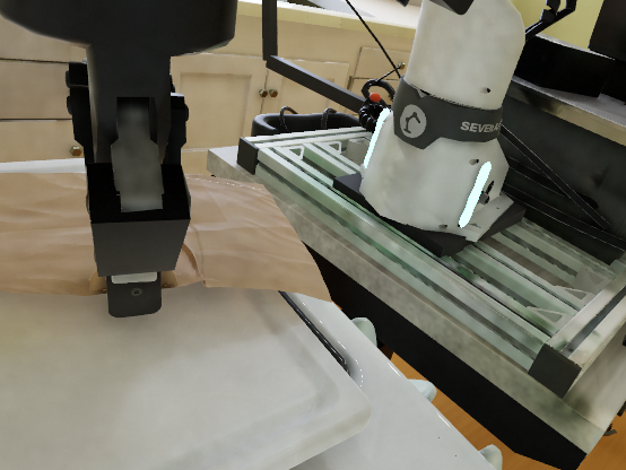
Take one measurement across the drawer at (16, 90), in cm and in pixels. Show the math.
Physical size ~ 15.2 cm
Endpoints: (16, 61), (16, 118)
Size in pixels = 118 - 61 = 57 px
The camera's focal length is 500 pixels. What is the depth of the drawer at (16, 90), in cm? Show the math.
Depth = focal length * physical size / size in pixels = 500 * 15.2 / 57 = 133.3 cm
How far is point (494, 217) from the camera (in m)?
0.621
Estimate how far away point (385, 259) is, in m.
0.561
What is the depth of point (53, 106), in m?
1.394
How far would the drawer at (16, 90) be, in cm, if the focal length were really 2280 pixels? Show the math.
Depth = focal length * physical size / size in pixels = 2280 * 15.2 / 57 = 608.0 cm
